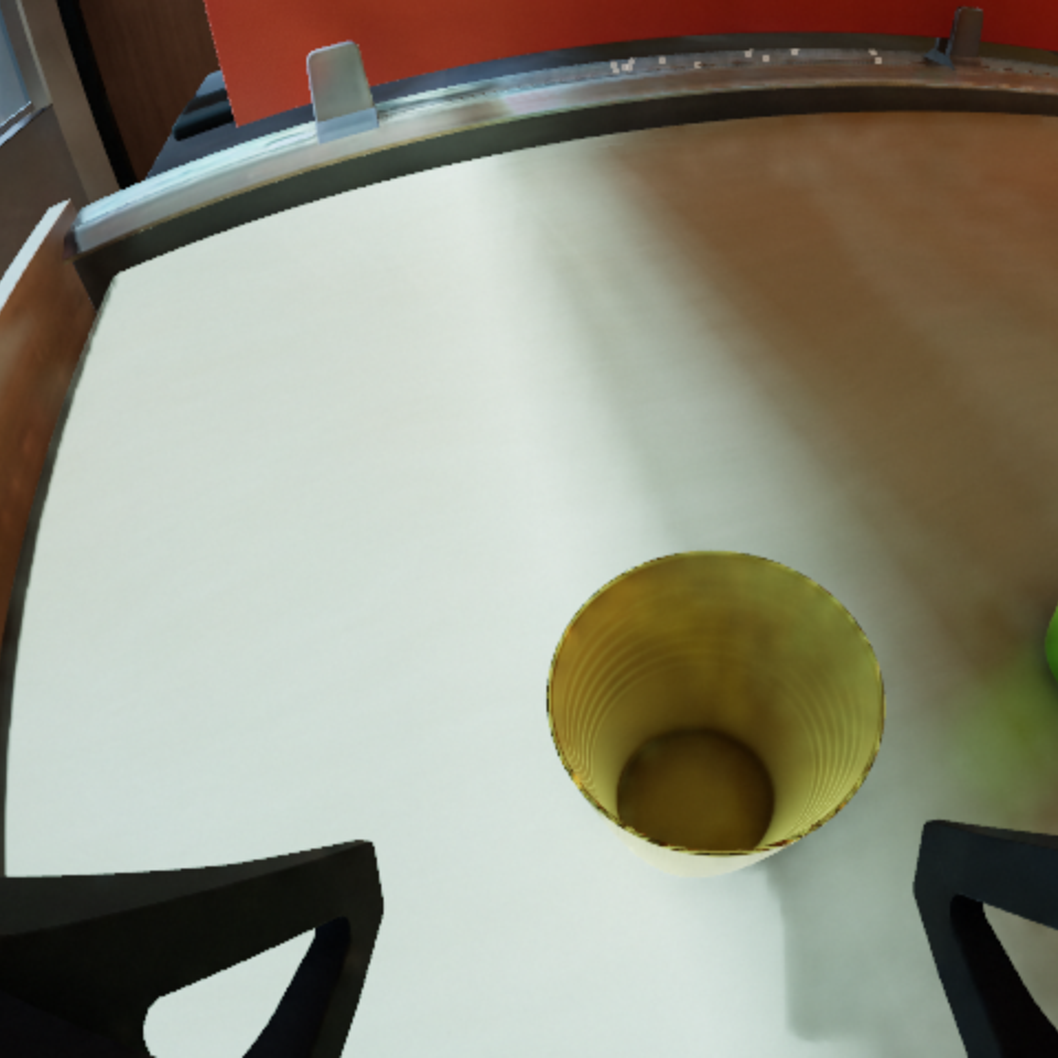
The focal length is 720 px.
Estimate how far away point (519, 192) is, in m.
0.501
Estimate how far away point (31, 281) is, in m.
0.391
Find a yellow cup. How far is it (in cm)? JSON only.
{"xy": [785, 730], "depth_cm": 20.9}
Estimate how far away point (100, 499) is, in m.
0.312
